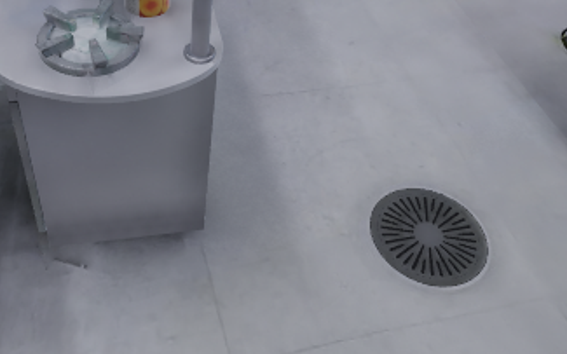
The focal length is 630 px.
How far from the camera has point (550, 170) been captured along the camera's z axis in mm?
1417

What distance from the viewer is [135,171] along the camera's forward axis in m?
1.018

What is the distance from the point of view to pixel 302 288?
3.732 ft

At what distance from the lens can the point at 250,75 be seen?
4.885 ft

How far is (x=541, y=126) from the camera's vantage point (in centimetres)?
150.8

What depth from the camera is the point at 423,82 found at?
1556 mm

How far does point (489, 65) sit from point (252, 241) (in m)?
0.844

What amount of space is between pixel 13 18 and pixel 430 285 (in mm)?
831

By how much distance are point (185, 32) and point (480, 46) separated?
42.25 inches

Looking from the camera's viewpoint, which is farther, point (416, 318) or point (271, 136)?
point (271, 136)

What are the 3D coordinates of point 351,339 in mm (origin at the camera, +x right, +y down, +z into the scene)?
(112, 270, 1089)

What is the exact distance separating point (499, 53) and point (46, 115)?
48.46 inches

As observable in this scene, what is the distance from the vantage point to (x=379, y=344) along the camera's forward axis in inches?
42.92

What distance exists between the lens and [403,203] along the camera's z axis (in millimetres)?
1297

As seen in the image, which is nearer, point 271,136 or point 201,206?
point 201,206

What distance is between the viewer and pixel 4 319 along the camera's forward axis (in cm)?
102.0

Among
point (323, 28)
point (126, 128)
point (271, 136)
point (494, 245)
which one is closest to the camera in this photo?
point (126, 128)

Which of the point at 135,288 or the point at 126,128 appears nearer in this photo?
the point at 126,128

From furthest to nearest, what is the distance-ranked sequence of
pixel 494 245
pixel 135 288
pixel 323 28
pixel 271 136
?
pixel 323 28, pixel 271 136, pixel 494 245, pixel 135 288

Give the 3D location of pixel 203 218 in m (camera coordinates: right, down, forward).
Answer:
(-0.149, 0.076, 1.162)

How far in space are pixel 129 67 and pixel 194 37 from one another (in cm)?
9.1

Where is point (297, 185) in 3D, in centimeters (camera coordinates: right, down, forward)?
(2.7, 1.6, 128.9)

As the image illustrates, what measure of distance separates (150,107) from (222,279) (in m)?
0.362
